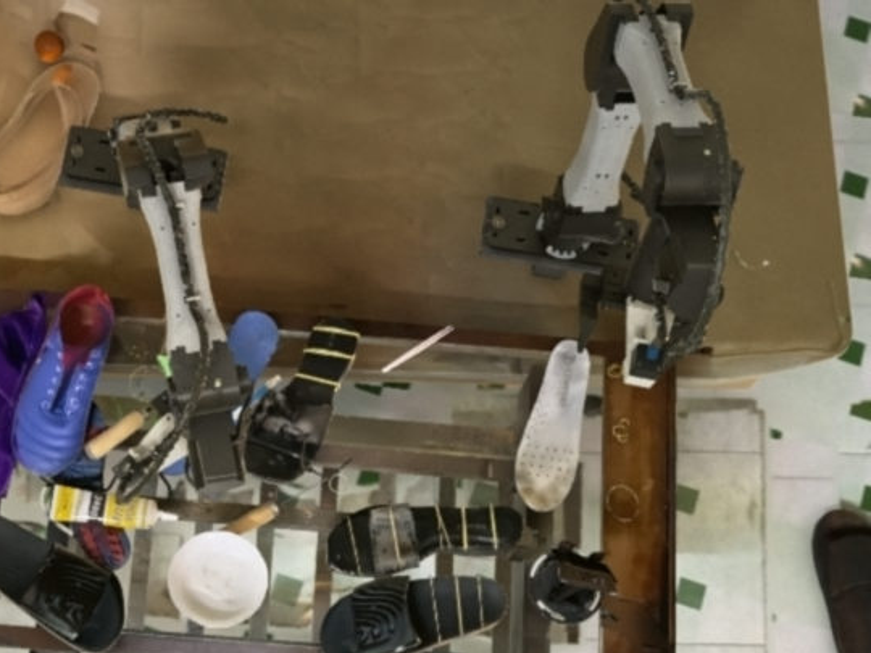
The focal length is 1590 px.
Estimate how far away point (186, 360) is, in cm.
167.3
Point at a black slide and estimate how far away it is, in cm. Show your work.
Pixel: (407, 628)
Endpoints: (319, 637), (504, 590)
Size in pixels = sqrt((504 - 319)^2 + (637 - 590)^2) = 191 px
True size ≈ 23.5 cm
Distance from the camera = focal length * true size / size in pixels = 1590 * 23.5 / 191 = 195.6 cm
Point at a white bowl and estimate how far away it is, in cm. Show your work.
Pixel: (212, 594)
Endpoints: (167, 578), (267, 578)
Size in pixels = 267 - 167 = 100 px
True size ≈ 11.9 cm
Distance from the camera = focal length * true size / size in pixels = 1590 * 11.9 / 100 = 189.2 cm
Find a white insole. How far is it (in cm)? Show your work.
Pixel: (550, 421)
Endpoints: (529, 420), (580, 430)
Size in pixels = sqrt((580 - 529)^2 + (430 - 420)^2) = 52 px
True size ≈ 6.8 cm
Distance from the camera = focal length * true size / size in pixels = 1590 * 6.8 / 52 = 207.9 cm
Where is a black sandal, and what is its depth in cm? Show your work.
Pixel: (416, 532)
Endpoints: (325, 550), (520, 513)
Size in pixels = sqrt((520 - 325)^2 + (550 - 513)^2) = 198 px
True size ≈ 24.6 cm
Distance from the camera = focal length * true size / size in pixels = 1590 * 24.6 / 198 = 197.5 cm
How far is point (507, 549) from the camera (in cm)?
197.6
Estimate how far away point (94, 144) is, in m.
2.087
